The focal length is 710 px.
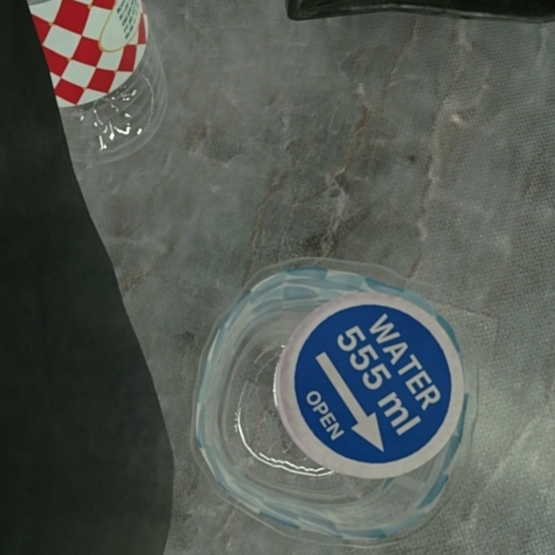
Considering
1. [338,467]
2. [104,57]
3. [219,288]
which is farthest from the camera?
[219,288]

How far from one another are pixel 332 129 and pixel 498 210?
0.083 metres

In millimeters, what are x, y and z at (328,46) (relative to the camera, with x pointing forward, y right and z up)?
(334, 24, 109)

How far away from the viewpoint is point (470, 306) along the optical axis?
310 millimetres

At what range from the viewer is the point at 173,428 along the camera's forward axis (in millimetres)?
296

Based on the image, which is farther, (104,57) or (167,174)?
(167,174)

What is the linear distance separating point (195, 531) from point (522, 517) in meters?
0.133

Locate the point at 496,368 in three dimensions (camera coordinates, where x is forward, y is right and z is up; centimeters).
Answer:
(30.4, 9.3, -3.9)

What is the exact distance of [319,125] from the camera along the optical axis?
32.6 cm

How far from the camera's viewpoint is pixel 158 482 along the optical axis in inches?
3.33

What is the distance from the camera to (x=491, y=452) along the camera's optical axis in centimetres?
29.7

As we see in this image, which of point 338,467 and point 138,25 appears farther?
point 138,25

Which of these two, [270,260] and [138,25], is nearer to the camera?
[138,25]

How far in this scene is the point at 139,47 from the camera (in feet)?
0.843

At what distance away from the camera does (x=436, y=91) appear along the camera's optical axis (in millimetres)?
330

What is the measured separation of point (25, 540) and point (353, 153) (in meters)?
0.295

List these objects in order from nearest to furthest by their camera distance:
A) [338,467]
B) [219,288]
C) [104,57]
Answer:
[338,467]
[104,57]
[219,288]

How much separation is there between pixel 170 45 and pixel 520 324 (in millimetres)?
204

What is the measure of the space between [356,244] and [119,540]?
0.841 ft

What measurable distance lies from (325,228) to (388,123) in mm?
58

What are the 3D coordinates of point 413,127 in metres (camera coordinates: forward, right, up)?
(0.326, 0.062, 0.069)

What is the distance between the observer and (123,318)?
0.063 m

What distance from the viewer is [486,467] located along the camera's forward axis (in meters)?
0.296
